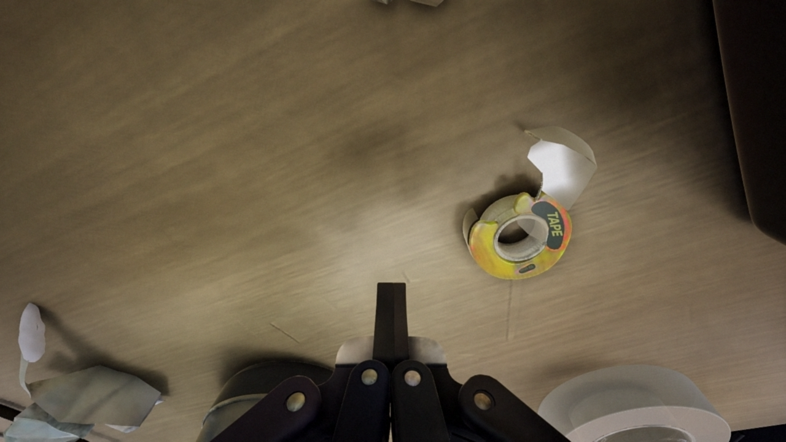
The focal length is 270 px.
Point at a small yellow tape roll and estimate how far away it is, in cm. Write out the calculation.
Pixel: (554, 201)
Opposite edges: (487, 272), (581, 138)
Apparent span = √((581 − 487)² + (272 − 138)²) = 164 px
True span ≈ 8.1 cm
Distance = focal length × true span / apparent span = 270 × 8.1 / 164 = 13.3 cm
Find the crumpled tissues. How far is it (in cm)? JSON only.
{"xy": [59, 401], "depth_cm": 20.5}
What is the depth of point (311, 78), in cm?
12.5
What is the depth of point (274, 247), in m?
0.172
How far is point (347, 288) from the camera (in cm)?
18.7
